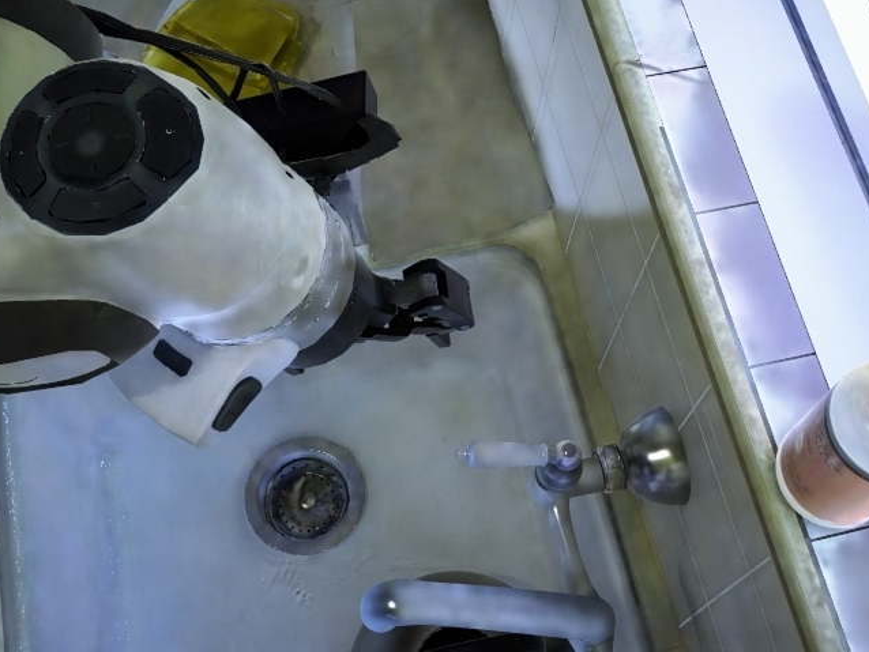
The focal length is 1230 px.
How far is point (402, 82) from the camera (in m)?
1.15
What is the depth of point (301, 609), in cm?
112.0
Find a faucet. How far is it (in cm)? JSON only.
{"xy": [557, 507], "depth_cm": 85.2}
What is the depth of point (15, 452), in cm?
100.6
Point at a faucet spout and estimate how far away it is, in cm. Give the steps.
Location: (388, 598)
Opposite edges: (361, 603), (615, 619)
Apparent span = √((615 - 361)² + (619 - 603)²) = 255 px
Actual span ≈ 16.7 cm
Depth = focal length × actual span / apparent span = 1230 × 16.7 / 255 = 80.6 cm
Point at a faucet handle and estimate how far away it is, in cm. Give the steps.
Location: (526, 452)
Opposite edges: (454, 454), (581, 454)
Apparent span = 581 - 454 = 127 px
Actual span ≈ 8.4 cm
Depth = focal length × actual span / apparent span = 1230 × 8.4 / 127 = 81.4 cm
